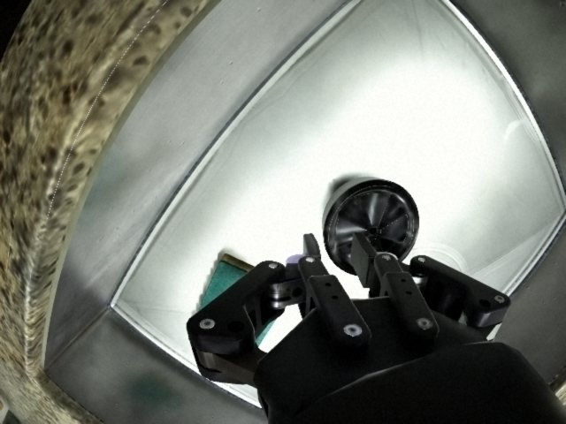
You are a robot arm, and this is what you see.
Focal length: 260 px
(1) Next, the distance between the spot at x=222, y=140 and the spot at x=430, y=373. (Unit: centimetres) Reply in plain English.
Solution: distance from the spot at x=222, y=140 to the spot at x=430, y=373 is roughly 21.4 centimeters
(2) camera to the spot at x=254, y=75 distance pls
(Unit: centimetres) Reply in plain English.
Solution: The z-distance from the camera to the spot at x=254, y=75 is 16.2 centimeters.
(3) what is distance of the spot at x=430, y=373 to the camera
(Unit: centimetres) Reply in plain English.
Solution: The spot at x=430, y=373 lies at roughly 3.4 centimeters from the camera.
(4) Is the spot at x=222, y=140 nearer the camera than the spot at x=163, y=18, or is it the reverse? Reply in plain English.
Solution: The nearer to the camera, of the spot at x=222, y=140 and the spot at x=163, y=18, is the spot at x=163, y=18.
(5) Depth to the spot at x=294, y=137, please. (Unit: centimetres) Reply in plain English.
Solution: Relative to the camera, the spot at x=294, y=137 sits at a depth of 21.2 centimeters.
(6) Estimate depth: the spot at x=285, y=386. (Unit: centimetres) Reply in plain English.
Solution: In this image, the depth of the spot at x=285, y=386 is roughly 5.8 centimeters.
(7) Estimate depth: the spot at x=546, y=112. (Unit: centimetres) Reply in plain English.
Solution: The spot at x=546, y=112 is at a depth of 15.8 centimeters.
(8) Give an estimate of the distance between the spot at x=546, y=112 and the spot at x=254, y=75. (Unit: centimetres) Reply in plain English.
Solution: The distance separating the spot at x=546, y=112 and the spot at x=254, y=75 is roughly 29.8 centimeters.
